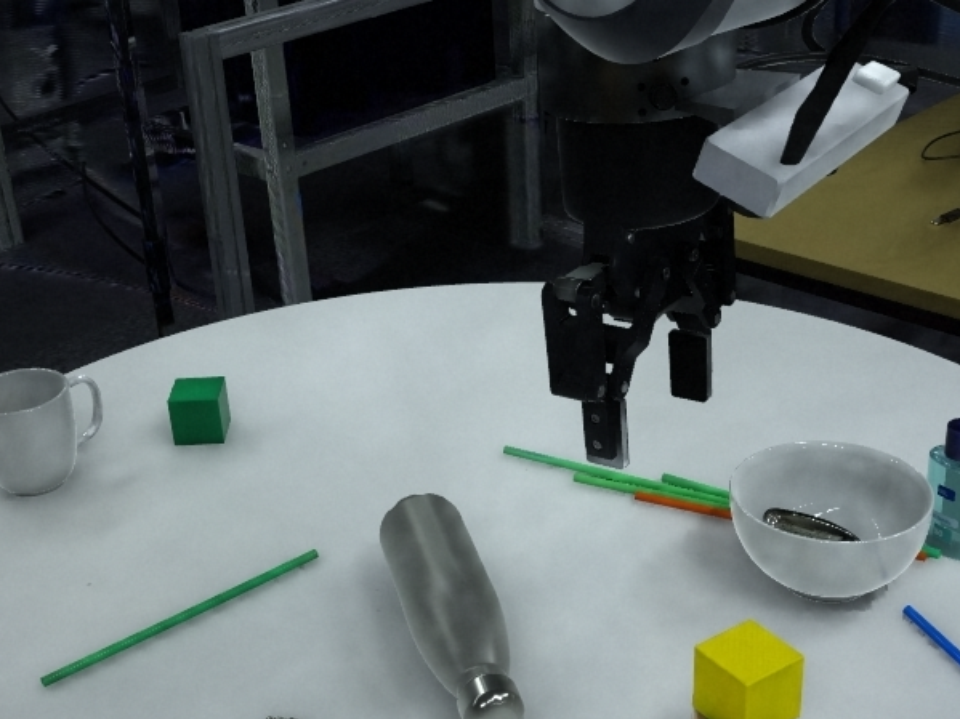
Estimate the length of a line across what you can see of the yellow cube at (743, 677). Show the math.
Real size ≈ 7.8 cm
Edge pixels: (700, 642), (795, 718)
Size in the image = √((795 − 700)² + (718 − 642)²) = 122 px
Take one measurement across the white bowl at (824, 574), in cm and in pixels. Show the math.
Real size ≈ 14.5 cm
Edge pixels: (732, 521), (931, 521)
Size in the image = 931 − 732 = 199 px
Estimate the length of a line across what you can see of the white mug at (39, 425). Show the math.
Real size ≈ 11.9 cm
Edge pixels: (25, 368), (56, 489)
Size in the image = √((56 − 25)² + (489 − 368)²) = 125 px
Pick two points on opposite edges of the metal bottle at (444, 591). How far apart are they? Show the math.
Real size ≈ 6.8 cm
Edge pixels: (402, 609), (487, 574)
Size in the image = √((487 − 402)² + (609 − 574)²) = 92 px
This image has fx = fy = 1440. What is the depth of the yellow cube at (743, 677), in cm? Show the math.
Depth = focal length × real size ÷ size in the image = 1440 × 7.8 ÷ 122 = 92.1 cm
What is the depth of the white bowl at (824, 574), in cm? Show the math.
Depth = focal length × real size ÷ size in the image = 1440 × 14.5 ÷ 199 = 104.9 cm
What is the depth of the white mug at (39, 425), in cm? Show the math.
Depth = focal length × real size ÷ size in the image = 1440 × 11.9 ÷ 125 = 137.1 cm
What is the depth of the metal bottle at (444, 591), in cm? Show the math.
Depth = focal length × real size ÷ size in the image = 1440 × 6.8 ÷ 92 = 106.4 cm
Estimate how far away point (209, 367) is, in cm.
155.4
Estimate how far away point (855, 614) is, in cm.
110.8
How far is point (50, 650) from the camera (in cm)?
112.4
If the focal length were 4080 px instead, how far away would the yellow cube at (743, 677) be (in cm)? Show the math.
Depth = focal length × real size ÷ size in the image = 4080 × 7.8 ÷ 122 = 260.9 cm
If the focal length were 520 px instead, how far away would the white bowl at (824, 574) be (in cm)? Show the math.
Depth = focal length × real size ÷ size in the image = 520 × 14.5 ÷ 199 = 37.9 cm
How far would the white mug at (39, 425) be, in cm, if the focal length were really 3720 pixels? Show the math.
Depth = focal length × real size ÷ size in the image = 3720 × 11.9 ÷ 125 = 354.1 cm
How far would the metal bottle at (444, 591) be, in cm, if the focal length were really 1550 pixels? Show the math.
Depth = focal length × real size ÷ size in the image = 1550 × 6.8 ÷ 92 = 114.6 cm
